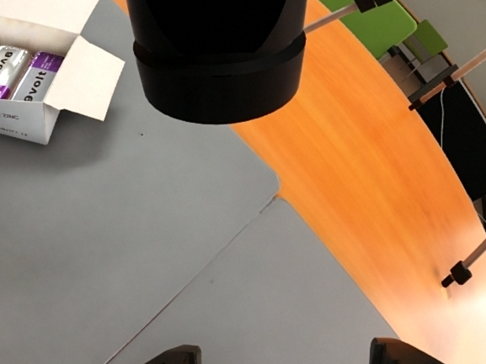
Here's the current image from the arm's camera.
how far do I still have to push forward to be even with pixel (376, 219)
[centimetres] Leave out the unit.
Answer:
19
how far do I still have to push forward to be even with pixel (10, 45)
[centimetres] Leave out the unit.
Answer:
5
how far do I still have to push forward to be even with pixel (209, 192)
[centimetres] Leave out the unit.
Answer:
10
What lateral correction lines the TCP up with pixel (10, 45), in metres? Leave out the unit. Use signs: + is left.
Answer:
0.14
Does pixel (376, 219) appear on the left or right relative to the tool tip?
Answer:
right
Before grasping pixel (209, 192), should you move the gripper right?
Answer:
no
